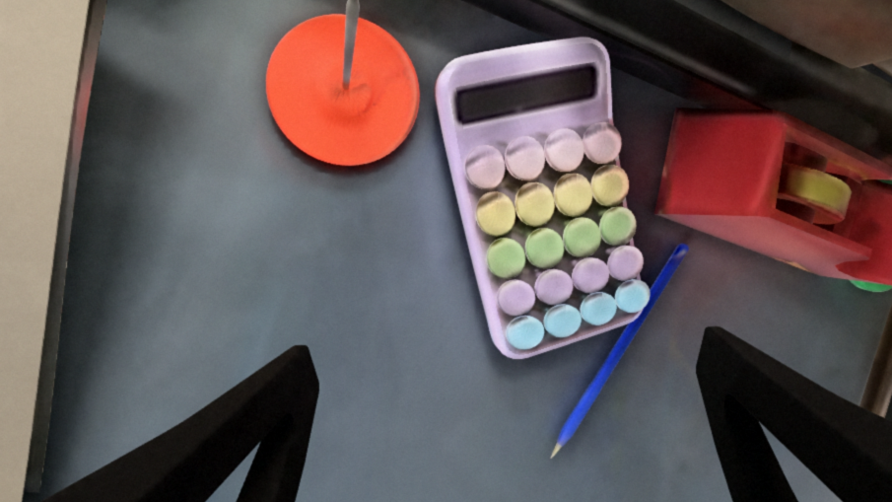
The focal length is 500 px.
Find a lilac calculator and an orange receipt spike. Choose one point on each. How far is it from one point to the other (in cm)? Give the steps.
Lilac calculator: pixel (565, 222), depth ≈ 25.2 cm
Orange receipt spike: pixel (366, 112), depth ≈ 22.6 cm
Gap in the image plane ≈ 10.4 cm
Depth gap = 25.2 − 22.6 = 2.6 cm
Distance = √(gap in the image plane² + depth gap²) = √(10.4² + 2.6²) = 10.7 cm
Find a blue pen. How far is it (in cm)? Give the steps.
Pixel: (669, 270)
Edge pixels: (551, 457), (685, 244)
Apparent size = √((685 − 551)² + (457 − 244)²) = 252 px
Physical size ≈ 14.1 cm
Distance from the camera = focal length × physical size / apparent size = 500 × 14.1 / 252 = 28.0 cm
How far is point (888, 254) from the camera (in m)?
0.269
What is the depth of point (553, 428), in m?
0.285
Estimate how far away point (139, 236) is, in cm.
21.5
